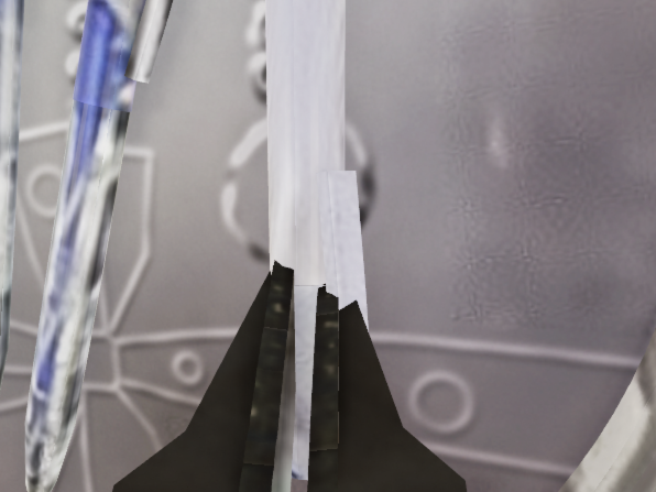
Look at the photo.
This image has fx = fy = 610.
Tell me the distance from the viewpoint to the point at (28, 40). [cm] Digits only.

12.2

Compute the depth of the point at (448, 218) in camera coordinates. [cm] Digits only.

10.5

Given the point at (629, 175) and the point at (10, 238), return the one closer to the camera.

point at (629, 175)

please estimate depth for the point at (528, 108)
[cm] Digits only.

9.9

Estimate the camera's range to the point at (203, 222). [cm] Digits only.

11.7

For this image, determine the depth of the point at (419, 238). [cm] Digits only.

10.7

